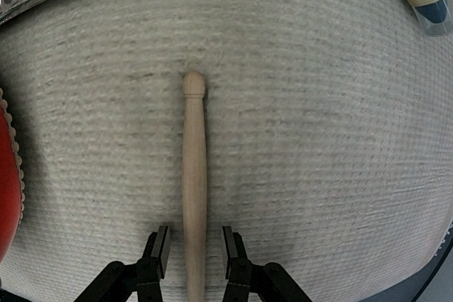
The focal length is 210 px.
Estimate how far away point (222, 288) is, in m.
0.19
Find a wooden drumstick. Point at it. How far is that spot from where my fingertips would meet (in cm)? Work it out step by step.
Where the fingertips would meet: pixel (195, 239), depth ~ 15.7 cm
Wooden drumstick: pixel (191, 179), depth ~ 13.4 cm
Ahead = object depth - fingertip depth = 13.4 - 15.7 = -2.3 cm
Right of the fingertips ~ -0.2 cm
Down from the fingertips ~ -4.8 cm
Distance = sqrt(ahead**2 + right**2 + down**2) = sqrt((-2.3)**2 + (-0.2)**2 + (-4.8)**2) = 5.3 cm
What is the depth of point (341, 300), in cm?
22.2
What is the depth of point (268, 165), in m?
0.15
